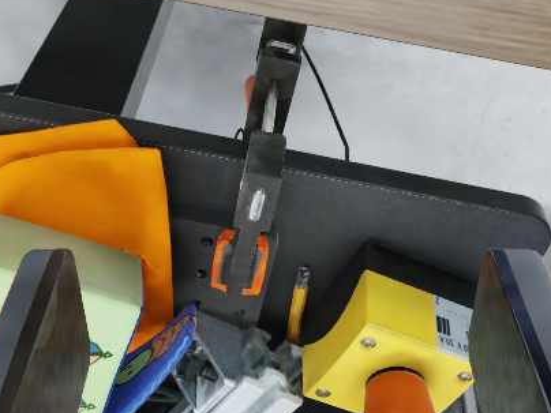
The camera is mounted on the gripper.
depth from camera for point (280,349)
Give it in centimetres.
45.0cm

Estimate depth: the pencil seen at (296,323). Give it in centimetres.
44.8cm

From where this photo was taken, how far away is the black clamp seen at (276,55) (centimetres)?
39.6cm

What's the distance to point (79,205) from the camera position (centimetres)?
38.1cm

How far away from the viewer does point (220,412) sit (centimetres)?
43.4cm

